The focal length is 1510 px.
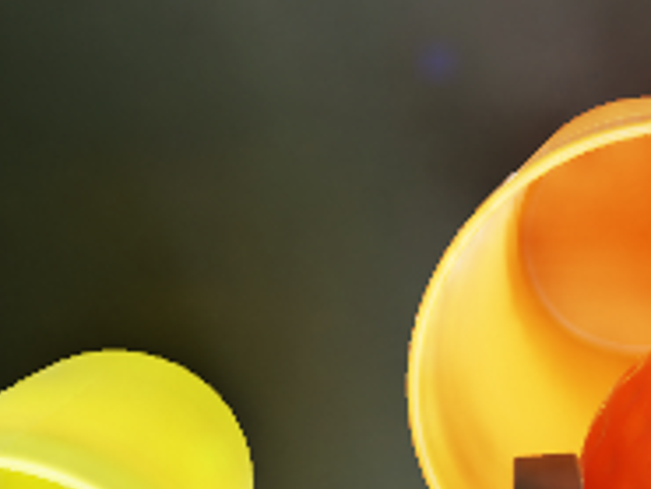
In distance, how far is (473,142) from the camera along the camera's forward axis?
11.65 inches

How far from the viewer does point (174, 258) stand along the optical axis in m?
0.308

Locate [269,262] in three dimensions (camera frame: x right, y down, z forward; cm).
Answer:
(-1.1, 0.3, 30.6)

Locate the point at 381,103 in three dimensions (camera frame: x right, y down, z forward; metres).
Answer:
(0.011, -0.028, 0.296)

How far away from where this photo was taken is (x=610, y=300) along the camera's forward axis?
0.974 feet

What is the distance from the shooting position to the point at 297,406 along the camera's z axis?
313 mm

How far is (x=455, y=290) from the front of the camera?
233 mm

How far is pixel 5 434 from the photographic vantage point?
24.2 cm

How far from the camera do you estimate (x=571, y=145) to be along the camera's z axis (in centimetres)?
20.7

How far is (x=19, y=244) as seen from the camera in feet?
1.020

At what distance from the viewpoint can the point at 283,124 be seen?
0.299 m
